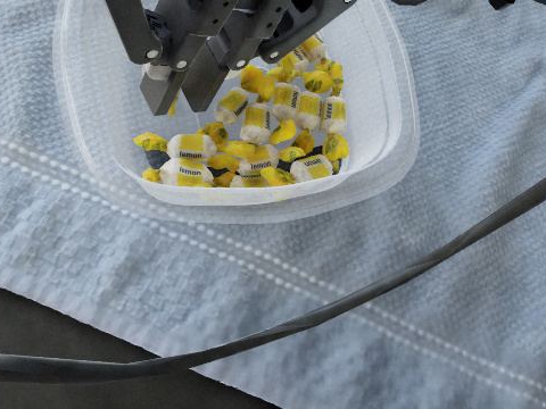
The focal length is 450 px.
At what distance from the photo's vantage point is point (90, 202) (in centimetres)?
24.1

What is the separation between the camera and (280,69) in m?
0.27

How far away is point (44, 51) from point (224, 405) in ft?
0.71

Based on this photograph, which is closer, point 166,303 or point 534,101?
point 166,303

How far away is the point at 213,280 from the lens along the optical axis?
23.6cm

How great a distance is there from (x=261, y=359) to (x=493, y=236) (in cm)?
15.5

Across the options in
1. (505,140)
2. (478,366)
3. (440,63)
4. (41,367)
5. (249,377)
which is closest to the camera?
(41,367)

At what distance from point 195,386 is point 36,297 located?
0.09m

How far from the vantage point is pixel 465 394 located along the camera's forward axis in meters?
0.24

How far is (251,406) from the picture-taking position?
0.730 ft

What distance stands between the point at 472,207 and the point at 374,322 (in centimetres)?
9.4

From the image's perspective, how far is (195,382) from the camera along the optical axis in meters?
0.22

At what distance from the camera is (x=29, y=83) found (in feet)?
0.83

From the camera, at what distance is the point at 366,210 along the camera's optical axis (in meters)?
0.26

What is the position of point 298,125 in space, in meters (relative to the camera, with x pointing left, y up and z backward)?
(-0.015, 0.047, -0.271)

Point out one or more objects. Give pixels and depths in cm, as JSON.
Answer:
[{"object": "sweet", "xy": [261, 153], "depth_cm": 25.2}]

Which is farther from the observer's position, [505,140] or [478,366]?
[505,140]

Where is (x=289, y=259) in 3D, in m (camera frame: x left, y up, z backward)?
(-0.009, -0.030, -0.246)
